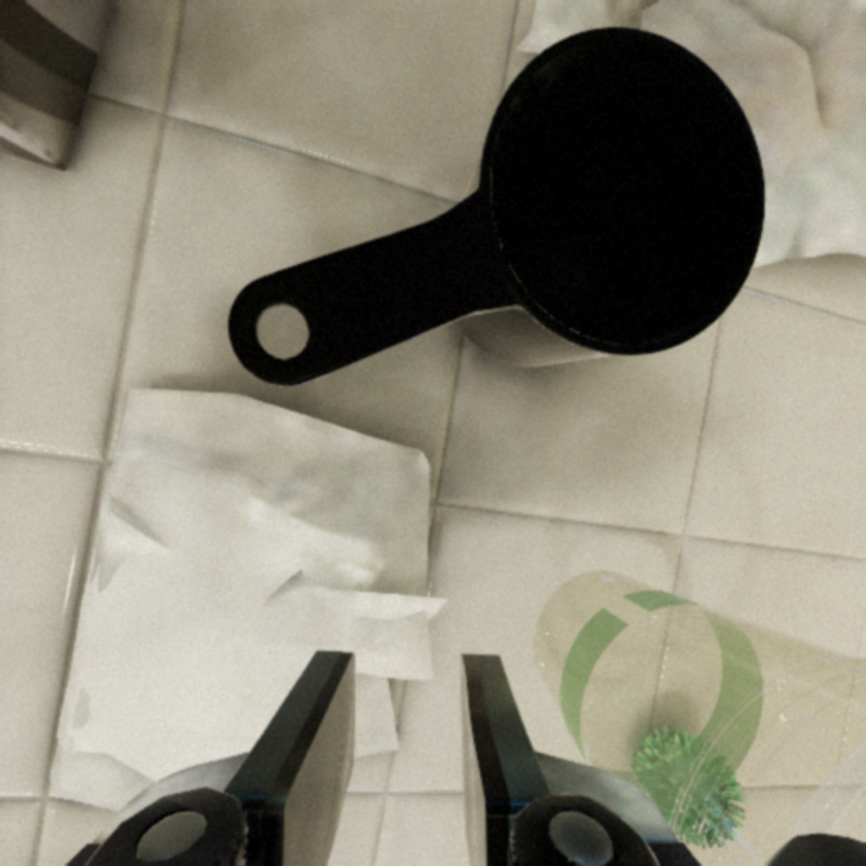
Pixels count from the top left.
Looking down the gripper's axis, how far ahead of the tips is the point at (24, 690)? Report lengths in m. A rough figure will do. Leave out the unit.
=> 0.06
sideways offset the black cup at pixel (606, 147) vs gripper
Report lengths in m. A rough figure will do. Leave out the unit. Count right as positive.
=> +0.06
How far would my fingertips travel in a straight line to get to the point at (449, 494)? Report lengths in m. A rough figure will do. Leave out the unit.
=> 0.09
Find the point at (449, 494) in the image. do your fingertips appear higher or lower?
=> lower
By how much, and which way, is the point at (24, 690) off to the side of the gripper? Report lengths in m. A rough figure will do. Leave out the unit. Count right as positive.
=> -0.12
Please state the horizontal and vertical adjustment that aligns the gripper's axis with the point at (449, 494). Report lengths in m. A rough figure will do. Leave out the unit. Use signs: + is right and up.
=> (+0.01, +0.03)
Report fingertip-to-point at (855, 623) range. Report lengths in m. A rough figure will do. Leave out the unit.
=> 0.25
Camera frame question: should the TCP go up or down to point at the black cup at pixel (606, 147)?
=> up
